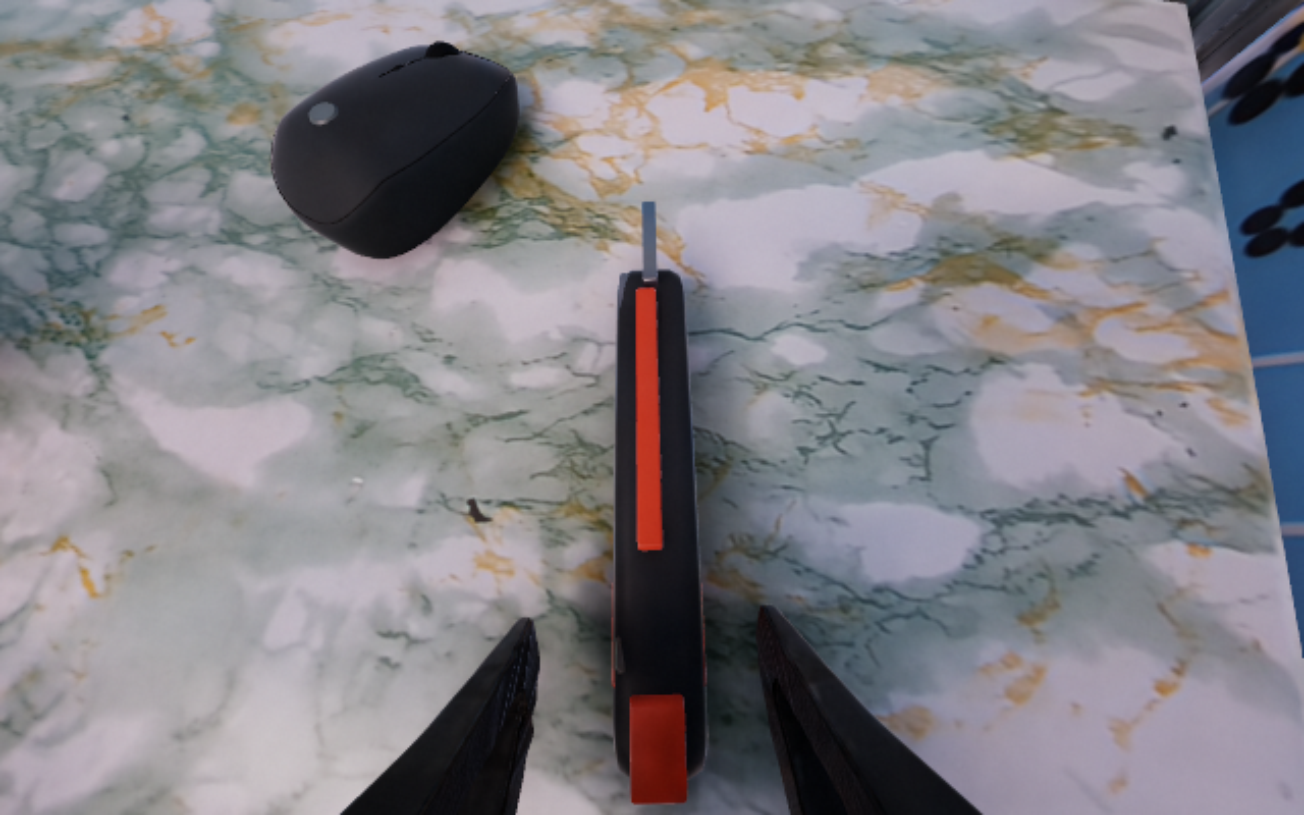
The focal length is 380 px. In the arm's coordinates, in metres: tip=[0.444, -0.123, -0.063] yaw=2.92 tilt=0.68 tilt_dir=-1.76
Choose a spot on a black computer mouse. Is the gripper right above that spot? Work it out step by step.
Black computer mouse: pixel (386, 176)
Where the gripper would land: (650, 621)
Gap right in the image ≈ -0.078 m
Gap up in the image ≈ 0.134 m
Image right, in the arm's axes = (cos(yaw), sin(yaw)) = (cos(2.92), sin(2.92)) = (-0.976, 0.220)
Image up, in the arm's axes = (-sin(yaw), cos(yaw)) = (-0.220, -0.976)
Move = gap right × image right + gap up × image up = -0.078 × (-0.976, 0.220) + 0.134 × (-0.220, -0.976) = (0.047, -0.148) m
Target = tip + move = (0.444, -0.123) + (0.047, -0.148) = (0.491, -0.271) m
Distance to move = √(0.047² + (-0.148)²) = 0.155 m
Lined up (within 0.02 m)? 0.155 ≥ 0.02, so no
